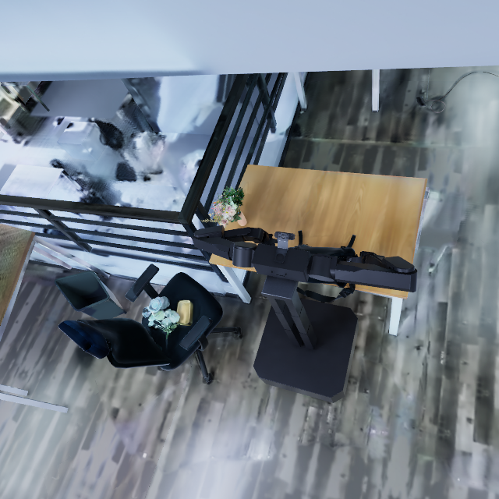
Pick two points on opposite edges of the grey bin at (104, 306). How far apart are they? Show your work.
True span: about 31.5 cm
Edges: (74, 309), (105, 285)
Apparent span = sqrt((105 - 74)^2 + (309 - 285)^2) = 39 px
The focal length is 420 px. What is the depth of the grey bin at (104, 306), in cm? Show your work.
Depth = focal length * true span / apparent span = 420 * 31.5 / 39 = 339.2 cm
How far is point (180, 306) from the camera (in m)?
2.93
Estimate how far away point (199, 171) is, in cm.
272.3
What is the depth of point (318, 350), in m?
2.75
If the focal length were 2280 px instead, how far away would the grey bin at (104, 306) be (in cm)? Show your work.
Depth = focal length * true span / apparent span = 2280 * 31.5 / 39 = 1841.5 cm
